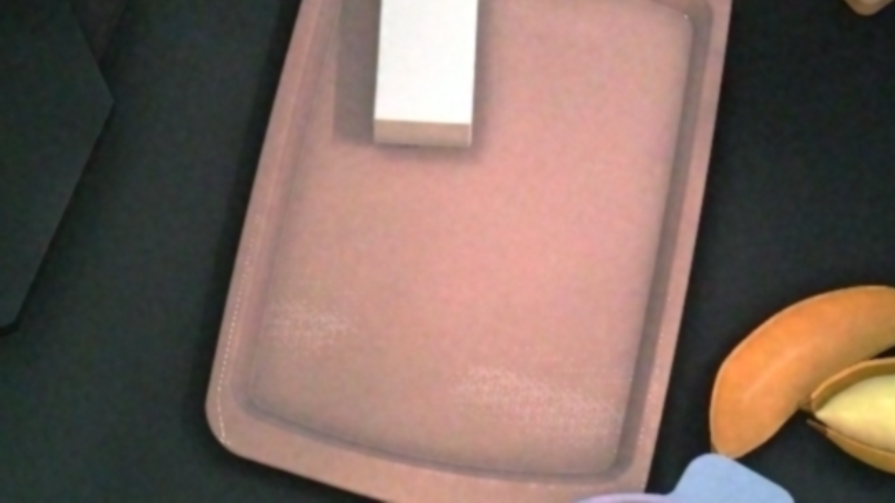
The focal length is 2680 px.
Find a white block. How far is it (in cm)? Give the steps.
Position in the image: (404, 114)
Opposite edges: (378, 42), (475, 46)
Size in the image = √((475 - 378)² + (46 - 42)²) = 97 px
True size ≈ 3.4 cm
Distance from the camera = focal length × true size / size in the image = 2680 × 3.4 / 97 = 93.9 cm
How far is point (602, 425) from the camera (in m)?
0.901
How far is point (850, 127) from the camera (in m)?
0.951
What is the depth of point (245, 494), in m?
0.888
